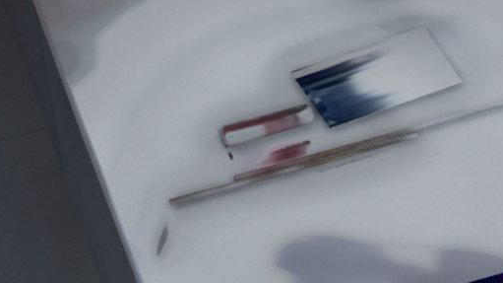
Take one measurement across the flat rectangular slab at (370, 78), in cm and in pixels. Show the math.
Real size ≈ 17.5 cm
Endpoints: (309, 100), (443, 54)
Apparent size = √((443 − 309)² + (100 − 54)²) = 142 px
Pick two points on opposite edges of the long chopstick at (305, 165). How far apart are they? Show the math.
Real size ≈ 30.2 cm
Endpoints: (169, 202), (418, 136)
Apparent size = √((418 − 169)² + (202 − 136)²) = 258 px
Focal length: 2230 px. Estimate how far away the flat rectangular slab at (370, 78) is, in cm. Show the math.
Distance = focal length × real size / apparent size = 2230 × 17.5 / 142 = 274.8 cm
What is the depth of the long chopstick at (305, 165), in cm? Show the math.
Distance = focal length × real size / apparent size = 2230 × 30.2 / 258 = 261.0 cm
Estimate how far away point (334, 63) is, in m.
2.691
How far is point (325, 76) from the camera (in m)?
2.677
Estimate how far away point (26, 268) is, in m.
3.471
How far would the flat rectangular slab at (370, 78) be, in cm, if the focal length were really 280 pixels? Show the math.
Distance = focal length × real size / apparent size = 280 × 17.5 / 142 = 34.5 cm
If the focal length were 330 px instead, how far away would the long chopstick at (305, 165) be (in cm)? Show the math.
Distance = focal length × real size / apparent size = 330 × 30.2 / 258 = 38.6 cm
